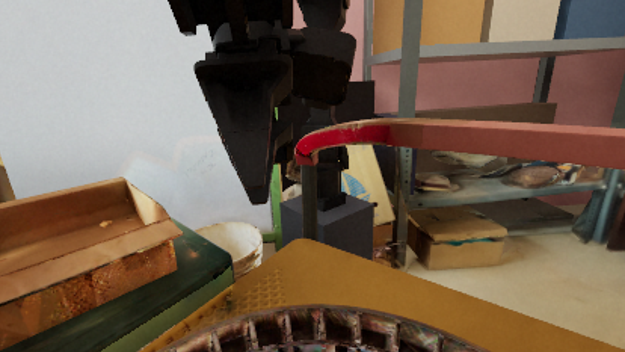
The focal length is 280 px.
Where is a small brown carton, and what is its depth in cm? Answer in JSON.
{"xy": [464, 233], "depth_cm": 103.4}
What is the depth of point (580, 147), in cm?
22.1
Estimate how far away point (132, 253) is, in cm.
32.5
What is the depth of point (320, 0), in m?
0.480
